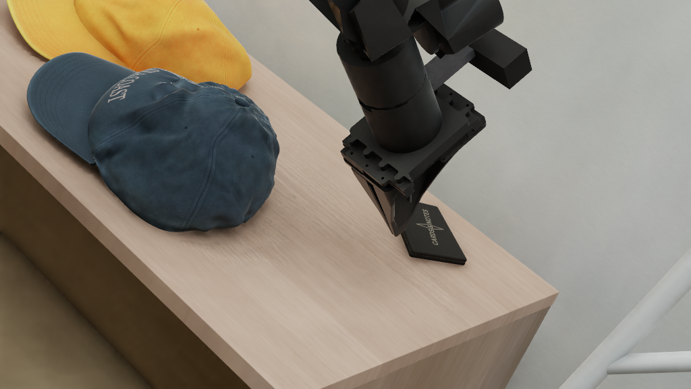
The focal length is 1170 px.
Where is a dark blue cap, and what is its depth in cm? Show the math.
Location: (94, 103)
Opposite edges: (33, 116), (273, 177)
Span in pixels = sqrt((273 - 33)^2 + (177 - 116)^2) = 248 px
Actual span ≈ 22.2 cm
Distance from the camera = focal length * actual span / span in pixels = 1170 * 22.2 / 248 = 104.7 cm
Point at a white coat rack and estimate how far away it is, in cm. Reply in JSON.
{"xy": [606, 362], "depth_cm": 78.3}
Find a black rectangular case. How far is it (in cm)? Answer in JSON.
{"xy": [424, 240], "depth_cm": 113.4}
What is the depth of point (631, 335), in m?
0.771
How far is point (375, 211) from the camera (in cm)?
116.6
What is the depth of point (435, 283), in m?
1.086
